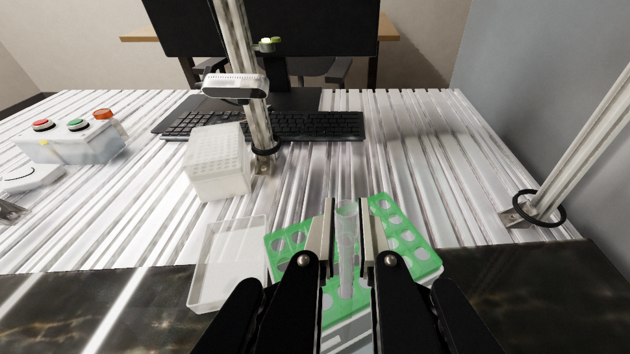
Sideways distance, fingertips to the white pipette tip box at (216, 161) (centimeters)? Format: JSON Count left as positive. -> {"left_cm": 19}
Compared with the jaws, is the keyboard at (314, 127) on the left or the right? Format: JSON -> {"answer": "left"}
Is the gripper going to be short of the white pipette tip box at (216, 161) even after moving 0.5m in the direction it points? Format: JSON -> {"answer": false}
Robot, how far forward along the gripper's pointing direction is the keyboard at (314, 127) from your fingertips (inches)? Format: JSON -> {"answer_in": 16}
